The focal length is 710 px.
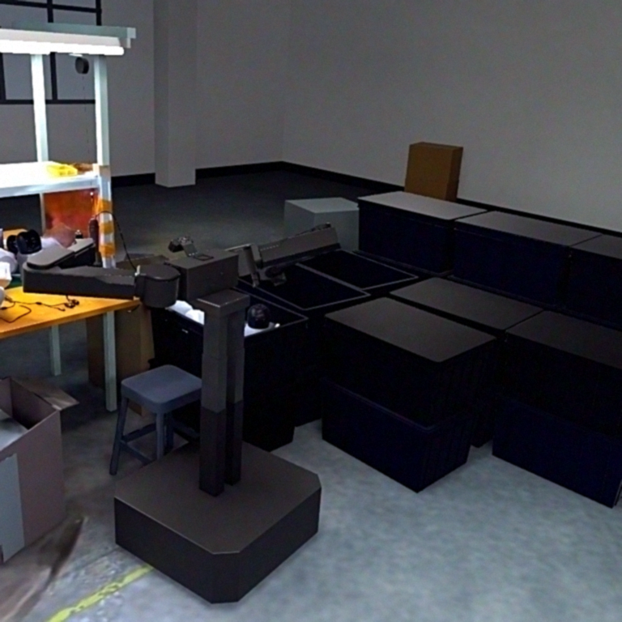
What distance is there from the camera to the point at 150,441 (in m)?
3.371

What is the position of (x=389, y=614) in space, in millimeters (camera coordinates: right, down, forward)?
(270, 1047, 2436)

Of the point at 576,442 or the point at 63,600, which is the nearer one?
the point at 63,600

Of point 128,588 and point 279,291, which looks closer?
point 128,588

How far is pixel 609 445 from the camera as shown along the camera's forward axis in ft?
9.949

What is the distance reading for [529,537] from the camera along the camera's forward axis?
2.887m

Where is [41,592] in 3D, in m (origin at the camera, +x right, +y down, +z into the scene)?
(-0.924, 0.965, 2.421)

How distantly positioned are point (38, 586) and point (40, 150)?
2.095 metres

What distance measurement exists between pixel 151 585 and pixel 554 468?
186.4cm

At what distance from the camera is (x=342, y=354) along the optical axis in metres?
3.263

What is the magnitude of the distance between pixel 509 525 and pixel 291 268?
1.839m

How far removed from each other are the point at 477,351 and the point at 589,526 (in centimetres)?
86.5

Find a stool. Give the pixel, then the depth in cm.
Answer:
(148, 389), 290.2 cm

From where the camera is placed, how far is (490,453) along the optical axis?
3.488 metres

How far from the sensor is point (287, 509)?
255.8 centimetres

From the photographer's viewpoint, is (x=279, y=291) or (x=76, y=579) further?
(x=279, y=291)

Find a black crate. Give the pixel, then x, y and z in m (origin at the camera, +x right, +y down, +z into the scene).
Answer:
(565,385), at (1.127, 0.331, 3.123)

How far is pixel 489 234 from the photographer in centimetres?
376.8

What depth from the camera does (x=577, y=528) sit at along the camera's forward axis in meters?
2.965
